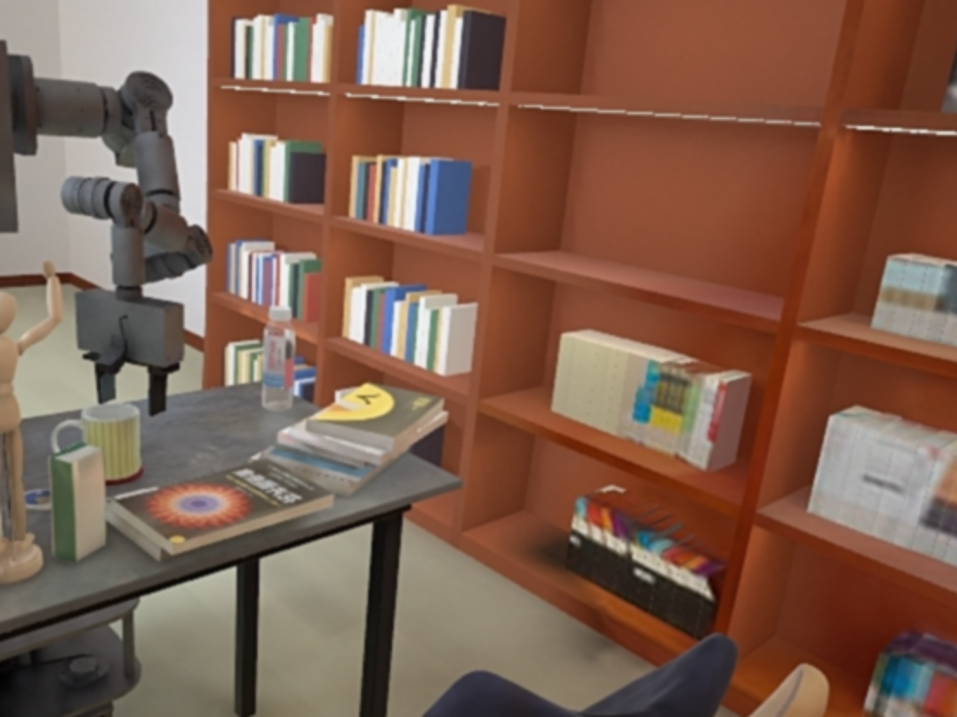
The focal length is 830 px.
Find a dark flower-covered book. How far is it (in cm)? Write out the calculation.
Location: (194, 507)
Endpoints: (135, 528), (314, 482)
Size in pixels = sqrt((314 - 135)^2 + (528 - 482)^2) = 185 px
Actual size: about 24.6 cm
Depth = focal length * actual size / size in pixels = 830 * 24.6 / 185 = 110.4 cm
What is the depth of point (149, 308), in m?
1.120
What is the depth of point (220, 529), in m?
1.010
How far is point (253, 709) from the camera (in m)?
1.835
